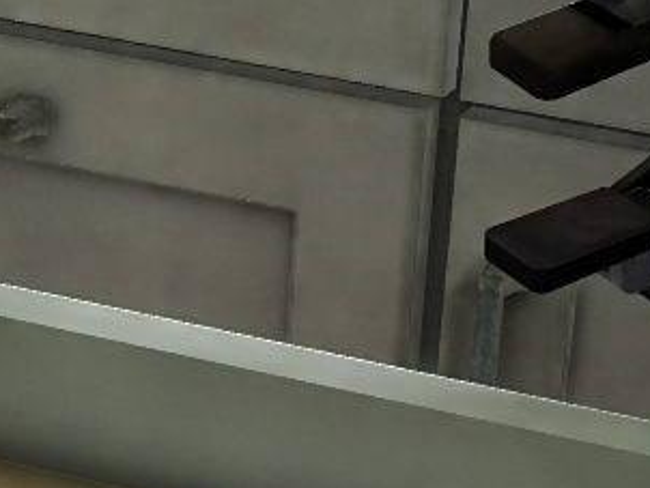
Operator: Relative to the camera, is the surface at column 532, row 31 nearer than the surface at column 489, row 332? Return JSON.
Robot: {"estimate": true}
Operator: What's the distance to the surface at column 612, row 37 from the camera position in feet? Return JSON.
Robot: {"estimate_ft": 2.2}
Operator: Give me the range from the camera to the surface at column 212, row 185. I need it in feet. Return JSON.
Robot: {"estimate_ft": 4.6}
Operator: please estimate depth for the surface at column 410, row 213
I need it in feet. Return JSON.
Robot: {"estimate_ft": 4.5}
Operator: What is the distance between the camera and the surface at column 483, row 104 in feet? Return JSON.
Robot: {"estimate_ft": 4.5}
Operator: depth of the surface at column 427, row 357
I need it in feet. Return JSON.
Robot: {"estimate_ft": 4.6}
